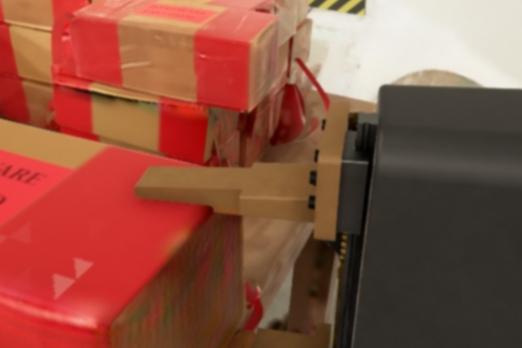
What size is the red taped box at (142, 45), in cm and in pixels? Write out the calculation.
True size ≈ 20.8 cm
Endpoints: (51, 31), (277, 66)
Apparent size = √((277 − 51)² + (66 − 31)²) = 229 px
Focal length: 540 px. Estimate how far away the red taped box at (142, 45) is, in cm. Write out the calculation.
Depth = focal length × true size / apparent size = 540 × 20.8 / 229 = 49.0 cm
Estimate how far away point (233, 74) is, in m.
0.471
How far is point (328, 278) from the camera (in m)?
1.002
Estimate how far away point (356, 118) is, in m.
0.166
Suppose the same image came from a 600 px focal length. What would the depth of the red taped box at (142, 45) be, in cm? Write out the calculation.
Depth = focal length × true size / apparent size = 600 × 20.8 / 229 = 54.5 cm
